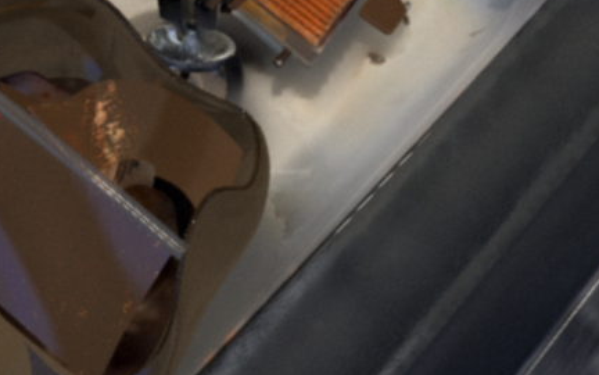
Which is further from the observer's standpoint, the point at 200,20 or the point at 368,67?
the point at 368,67

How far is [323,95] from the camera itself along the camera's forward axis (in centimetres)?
54.4

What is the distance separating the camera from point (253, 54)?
0.547 metres

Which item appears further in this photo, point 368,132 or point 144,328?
point 368,132

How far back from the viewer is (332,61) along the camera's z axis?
0.550 meters

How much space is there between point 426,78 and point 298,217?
0.131m

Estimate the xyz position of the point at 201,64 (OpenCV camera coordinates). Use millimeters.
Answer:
(-61, -76, 485)

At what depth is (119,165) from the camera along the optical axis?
0.479 meters

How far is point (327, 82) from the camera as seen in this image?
54.6 cm

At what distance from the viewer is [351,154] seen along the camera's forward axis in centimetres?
52.2

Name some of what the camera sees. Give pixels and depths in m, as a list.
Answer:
- brown translucent container [94, 281]: 0.380 m

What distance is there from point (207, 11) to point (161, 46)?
0.077 metres

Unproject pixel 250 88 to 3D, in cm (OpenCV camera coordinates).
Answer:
(-3.4, -6.8, 54.1)

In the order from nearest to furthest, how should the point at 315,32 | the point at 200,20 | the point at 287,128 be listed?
1. the point at 200,20
2. the point at 315,32
3. the point at 287,128

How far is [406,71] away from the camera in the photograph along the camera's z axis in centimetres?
54.8

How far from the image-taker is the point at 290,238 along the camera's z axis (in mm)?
497

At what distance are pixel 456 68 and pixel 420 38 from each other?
0.048m

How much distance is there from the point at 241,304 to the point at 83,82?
0.581ft
